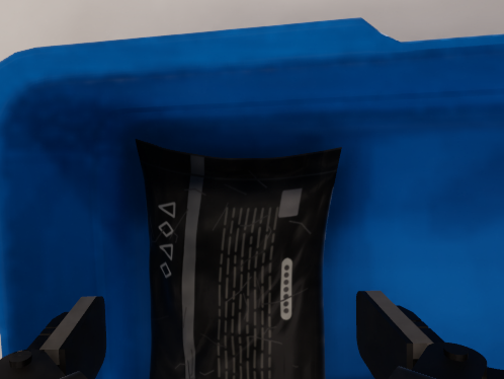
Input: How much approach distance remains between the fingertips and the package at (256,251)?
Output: 0.8 cm.
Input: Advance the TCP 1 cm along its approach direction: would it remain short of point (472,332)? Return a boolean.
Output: True
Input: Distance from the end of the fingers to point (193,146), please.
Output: 7.3 cm.
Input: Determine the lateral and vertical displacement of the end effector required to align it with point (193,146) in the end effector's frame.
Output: Left by 1.5 cm / up by 5.7 cm.
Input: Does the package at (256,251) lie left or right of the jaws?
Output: Right.
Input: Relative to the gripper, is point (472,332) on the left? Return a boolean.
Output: False
